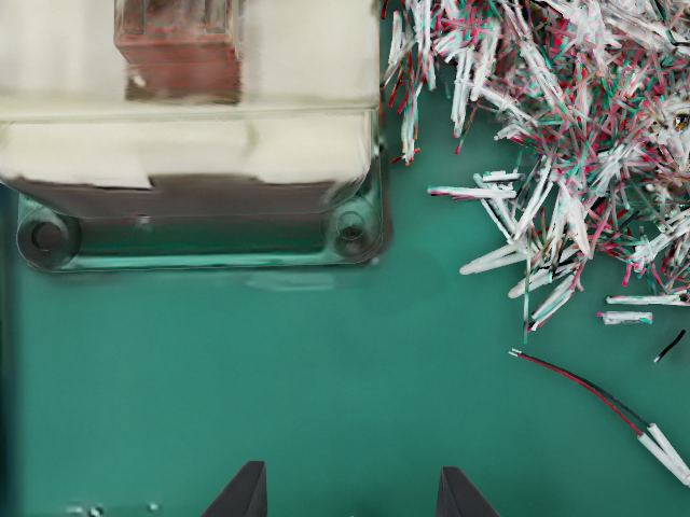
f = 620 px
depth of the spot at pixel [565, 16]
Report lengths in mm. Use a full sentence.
The spot at pixel [565, 16] is at a depth of 189 millimetres.
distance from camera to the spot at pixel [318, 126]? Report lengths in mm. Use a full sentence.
The spot at pixel [318, 126] appears at a camera distance of 164 millimetres.
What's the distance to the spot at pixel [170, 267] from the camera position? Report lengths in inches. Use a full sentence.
Measured from the camera, the spot at pixel [170, 267] is 7.5 inches away.
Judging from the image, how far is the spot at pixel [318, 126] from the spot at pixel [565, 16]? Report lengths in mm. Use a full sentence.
The spot at pixel [318, 126] and the spot at pixel [565, 16] are 88 millimetres apart.
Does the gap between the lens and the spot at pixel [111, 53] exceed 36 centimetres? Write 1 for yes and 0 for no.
0
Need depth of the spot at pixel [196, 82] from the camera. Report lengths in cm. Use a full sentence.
Measured from the camera, the spot at pixel [196, 82] is 15.8 centimetres away.
